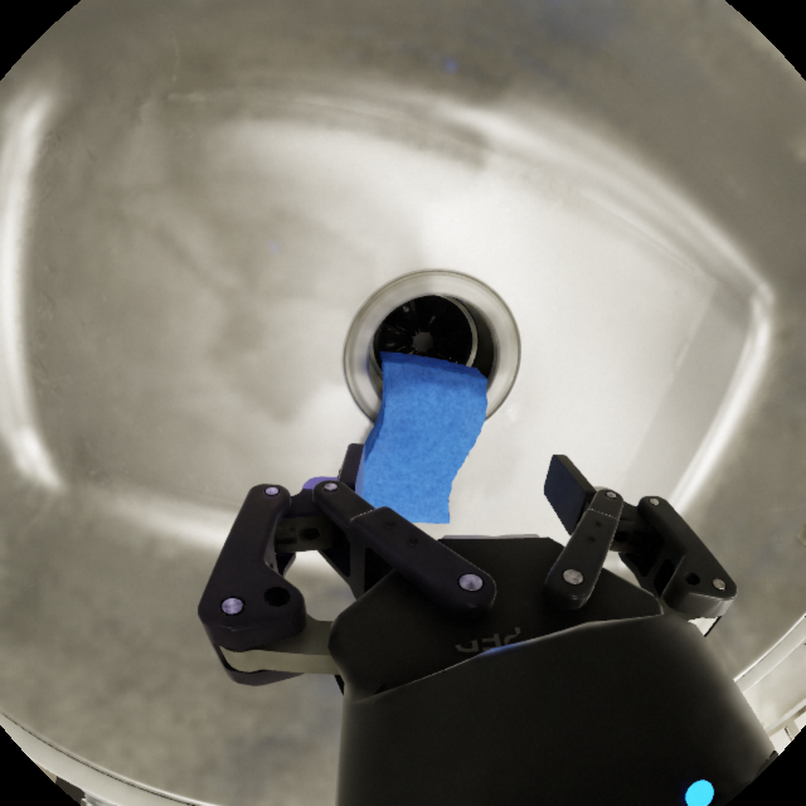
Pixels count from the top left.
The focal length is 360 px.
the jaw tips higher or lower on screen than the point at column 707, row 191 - lower
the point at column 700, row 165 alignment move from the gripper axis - 158 millimetres to the right / 177 millimetres up
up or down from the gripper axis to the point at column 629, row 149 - up
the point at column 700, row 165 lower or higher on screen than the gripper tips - higher
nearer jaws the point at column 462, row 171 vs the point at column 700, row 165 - the point at column 462, row 171
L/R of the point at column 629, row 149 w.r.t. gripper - right
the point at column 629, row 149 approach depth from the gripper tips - 34 millimetres
